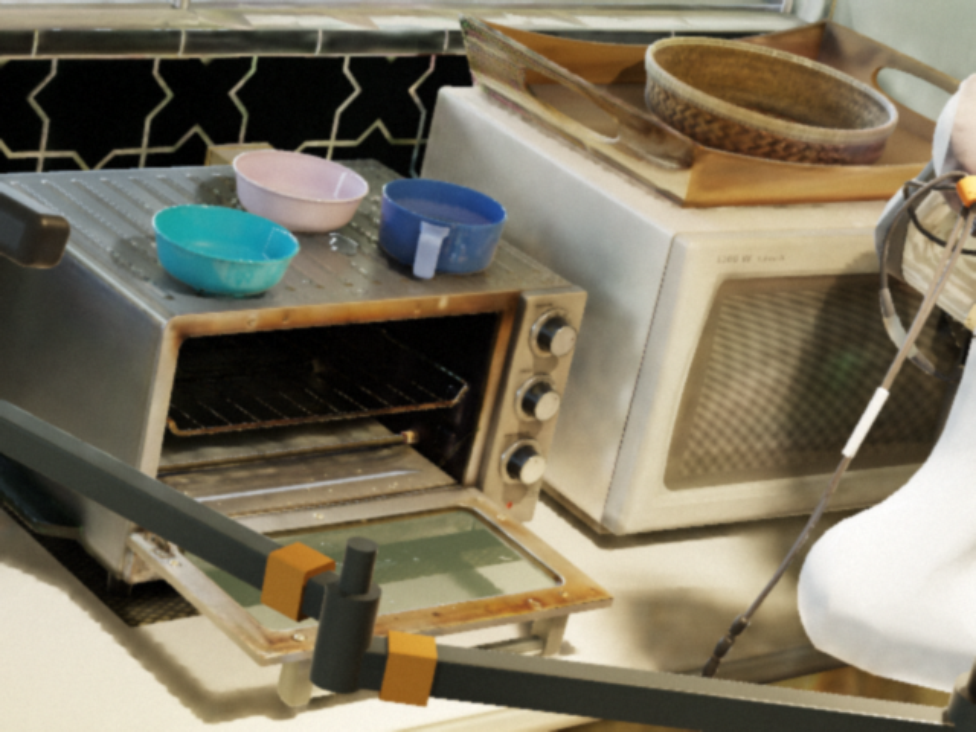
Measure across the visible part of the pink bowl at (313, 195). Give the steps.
True size ≈ 10.3 cm
Edge pixels: (236, 177), (356, 207)
Apparent size = sqrt((356 - 236)^2 + (207 - 177)^2) = 124 px
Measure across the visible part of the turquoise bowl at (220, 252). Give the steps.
True size ≈ 10.5 cm
Edge pixels: (155, 238), (289, 265)
Apparent size = sqrt((289 - 155)^2 + (265 - 238)^2) = 137 px
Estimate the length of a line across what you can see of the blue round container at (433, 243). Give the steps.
True size ≈ 10.1 cm
Edge pixels: (380, 222), (500, 239)
Apparent size = sqrt((500 - 380)^2 + (239 - 222)^2) = 121 px
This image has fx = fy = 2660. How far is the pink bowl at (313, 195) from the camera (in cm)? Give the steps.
Distance = focal length * true size / apparent size = 2660 * 10.3 / 124 = 221.0 cm
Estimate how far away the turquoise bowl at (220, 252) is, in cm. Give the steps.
Distance = focal length * true size / apparent size = 2660 * 10.5 / 137 = 203.9 cm
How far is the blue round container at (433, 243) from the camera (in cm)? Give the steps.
Distance = focal length * true size / apparent size = 2660 * 10.1 / 121 = 222.0 cm
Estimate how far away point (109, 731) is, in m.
1.933
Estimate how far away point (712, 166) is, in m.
2.321
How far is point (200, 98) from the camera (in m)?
2.482
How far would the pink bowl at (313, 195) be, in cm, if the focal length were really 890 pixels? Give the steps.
Distance = focal length * true size / apparent size = 890 * 10.3 / 124 = 73.9 cm
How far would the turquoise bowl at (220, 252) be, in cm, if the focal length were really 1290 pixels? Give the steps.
Distance = focal length * true size / apparent size = 1290 * 10.5 / 137 = 98.9 cm
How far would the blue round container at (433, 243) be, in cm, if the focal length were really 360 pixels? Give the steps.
Distance = focal length * true size / apparent size = 360 * 10.1 / 121 = 30.0 cm
